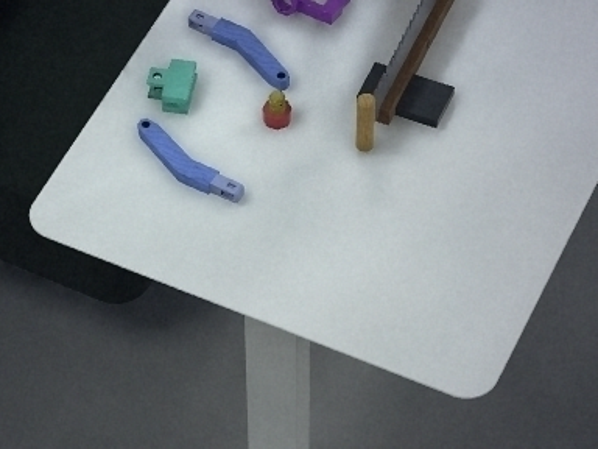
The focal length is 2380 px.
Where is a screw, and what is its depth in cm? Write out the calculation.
Location: (279, 114)
Edge pixels: (261, 118), (289, 104)
Apparent size = √((289 − 261)² + (118 − 104)²) = 31 px
Real size ≈ 3.8 cm
Distance from the camera = focal length × real size / apparent size = 2380 × 3.8 / 31 = 291.7 cm
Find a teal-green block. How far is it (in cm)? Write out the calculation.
Location: (173, 80)
Edge pixels: (167, 112), (174, 59)
Apparent size = √((174 − 167)² + (112 − 59)²) = 53 px
Real size ≈ 6.8 cm
Distance from the camera = focal length × real size / apparent size = 2380 × 6.8 / 53 = 305.4 cm
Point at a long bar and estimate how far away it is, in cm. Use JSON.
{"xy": [418, 98], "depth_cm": 293.4}
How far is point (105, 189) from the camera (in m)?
2.88
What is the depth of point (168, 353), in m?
3.68
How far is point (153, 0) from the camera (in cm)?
369.3
